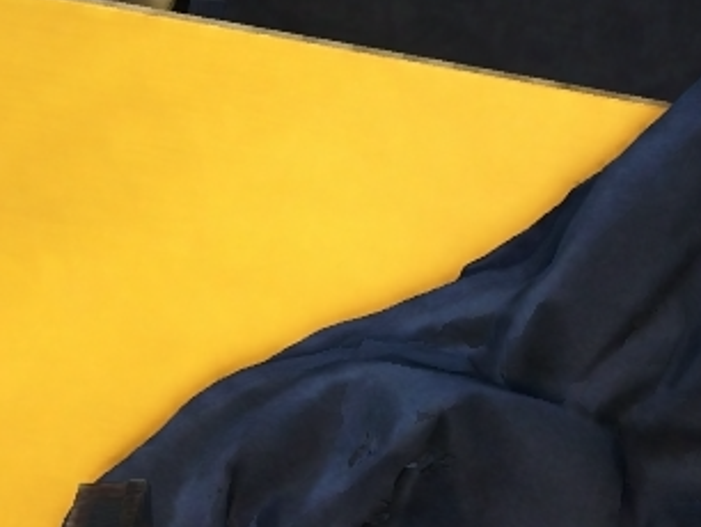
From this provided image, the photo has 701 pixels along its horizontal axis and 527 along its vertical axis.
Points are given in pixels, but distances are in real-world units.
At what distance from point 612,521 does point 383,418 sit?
85 millimetres

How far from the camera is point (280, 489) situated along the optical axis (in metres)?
0.546

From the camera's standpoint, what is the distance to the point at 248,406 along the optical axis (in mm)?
542

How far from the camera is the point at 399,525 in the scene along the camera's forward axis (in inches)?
21.71

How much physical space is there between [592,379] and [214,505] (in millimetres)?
133

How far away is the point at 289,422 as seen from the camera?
1.778 ft

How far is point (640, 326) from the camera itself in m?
0.540

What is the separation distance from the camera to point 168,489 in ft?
1.786

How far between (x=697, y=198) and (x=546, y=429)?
0.300 feet

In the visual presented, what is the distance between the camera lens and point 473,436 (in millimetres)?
543

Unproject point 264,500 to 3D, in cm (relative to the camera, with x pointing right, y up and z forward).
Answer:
(-2.9, -8.0, 54.7)

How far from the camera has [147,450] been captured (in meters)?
0.543

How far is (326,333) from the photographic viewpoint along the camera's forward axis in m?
0.542

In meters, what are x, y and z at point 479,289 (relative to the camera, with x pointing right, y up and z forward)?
(0.043, -0.009, 0.537)

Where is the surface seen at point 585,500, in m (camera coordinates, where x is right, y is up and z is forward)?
(0.078, -0.079, 0.548)
